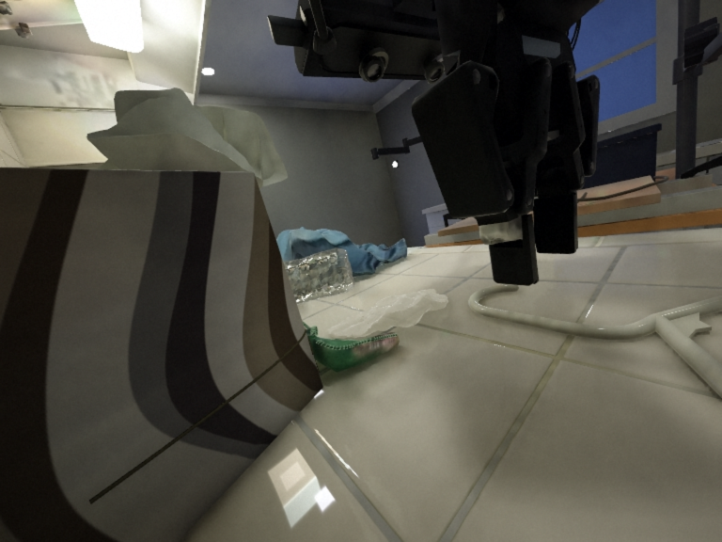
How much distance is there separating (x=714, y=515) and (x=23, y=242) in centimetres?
19.5

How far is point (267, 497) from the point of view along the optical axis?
0.317 ft

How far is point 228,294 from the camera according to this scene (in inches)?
4.39

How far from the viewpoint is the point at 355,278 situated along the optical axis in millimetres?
408

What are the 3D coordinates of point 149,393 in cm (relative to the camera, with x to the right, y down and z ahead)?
(-7.3, 4.2, 8.6)

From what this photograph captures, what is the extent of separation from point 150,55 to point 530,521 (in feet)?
3.74

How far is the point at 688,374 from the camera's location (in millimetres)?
102

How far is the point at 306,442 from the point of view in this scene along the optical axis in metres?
0.12

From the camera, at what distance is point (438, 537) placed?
2.87 inches

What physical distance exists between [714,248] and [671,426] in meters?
0.22

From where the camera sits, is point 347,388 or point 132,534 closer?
point 132,534

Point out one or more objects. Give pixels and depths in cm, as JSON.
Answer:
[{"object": "white hanger", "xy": [680, 340], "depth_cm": 11.3}]

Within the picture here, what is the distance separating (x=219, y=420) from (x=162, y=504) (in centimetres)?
2.7

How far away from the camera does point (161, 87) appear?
0.84 m

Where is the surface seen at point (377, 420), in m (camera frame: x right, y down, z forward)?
(0.008, 0.071, 0.119)

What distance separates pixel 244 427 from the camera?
4.38 inches

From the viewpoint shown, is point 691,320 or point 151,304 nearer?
point 151,304

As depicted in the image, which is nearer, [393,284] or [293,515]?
[293,515]
